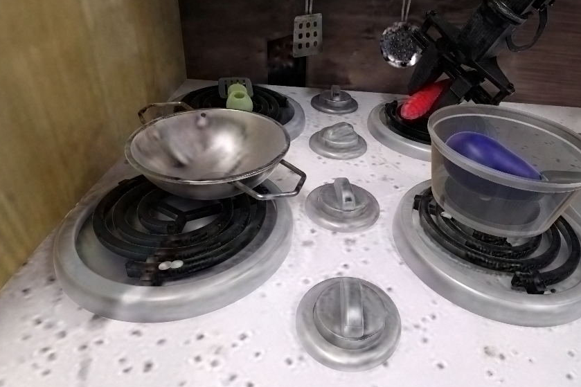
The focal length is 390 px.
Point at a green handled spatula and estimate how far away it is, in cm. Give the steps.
Position in the image: (243, 94)
Edge pixels: (219, 94), (253, 94)
Apparent size = 253 - 219 = 34 px
Actual size: about 3.2 cm
Depth = focal length * actual size / apparent size = 390 * 3.2 / 34 = 36.7 cm
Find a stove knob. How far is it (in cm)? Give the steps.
Position in the image: (352, 307)
Edge pixels: (324, 289), (375, 341)
Apparent size = sqrt((375 - 324)^2 + (341 - 289)^2) = 73 px
Actual size: about 3.6 cm
Depth = focal length * actual size / apparent size = 390 * 3.6 / 73 = 19.2 cm
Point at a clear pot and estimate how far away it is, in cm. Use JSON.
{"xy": [481, 186], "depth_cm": 22.2}
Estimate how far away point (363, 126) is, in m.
0.41
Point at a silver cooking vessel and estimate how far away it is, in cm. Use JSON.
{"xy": [190, 149], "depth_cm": 27.4}
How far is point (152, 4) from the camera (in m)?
0.36
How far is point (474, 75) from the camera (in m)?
0.33
